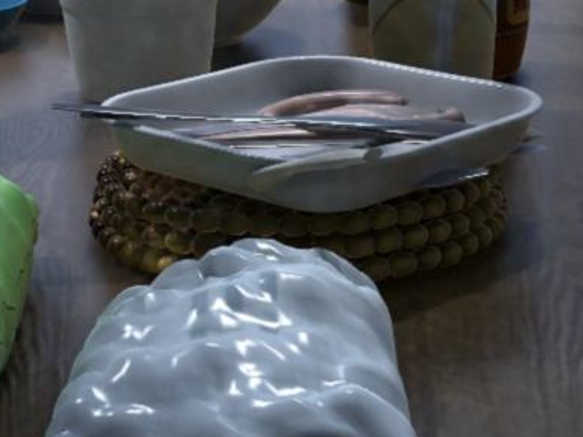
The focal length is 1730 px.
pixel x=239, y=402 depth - 47.8 cm
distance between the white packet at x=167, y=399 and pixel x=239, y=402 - 2.0 cm
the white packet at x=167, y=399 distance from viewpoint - 48.2 cm
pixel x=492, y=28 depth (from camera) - 84.3 cm
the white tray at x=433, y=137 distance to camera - 66.9 cm
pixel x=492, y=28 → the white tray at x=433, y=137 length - 19.0 cm
